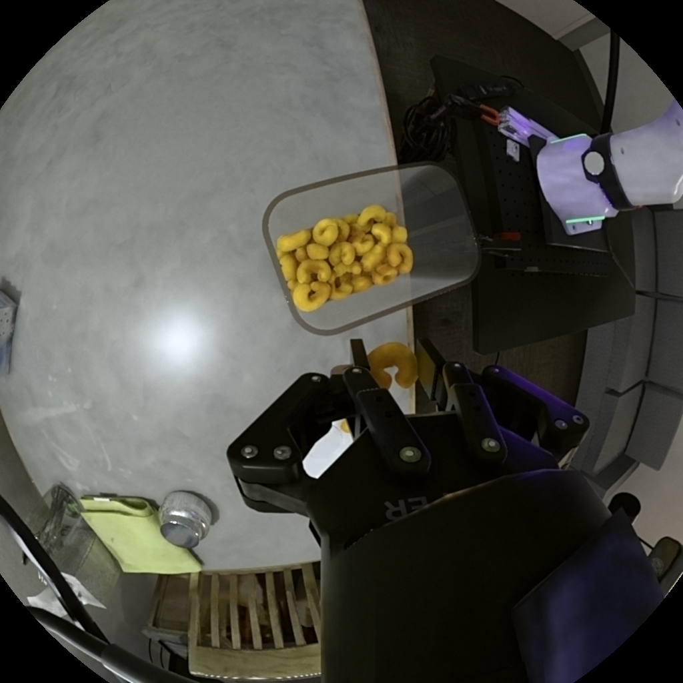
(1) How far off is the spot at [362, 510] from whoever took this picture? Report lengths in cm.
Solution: 6.3
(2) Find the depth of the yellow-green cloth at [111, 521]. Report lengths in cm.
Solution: 29.9
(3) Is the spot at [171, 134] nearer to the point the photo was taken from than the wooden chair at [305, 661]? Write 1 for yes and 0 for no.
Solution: 1
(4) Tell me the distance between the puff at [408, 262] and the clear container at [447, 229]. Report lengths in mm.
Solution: 73
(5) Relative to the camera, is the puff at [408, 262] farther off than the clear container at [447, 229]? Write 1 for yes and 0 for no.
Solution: 1
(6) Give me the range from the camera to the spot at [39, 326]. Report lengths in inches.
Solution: 9.7
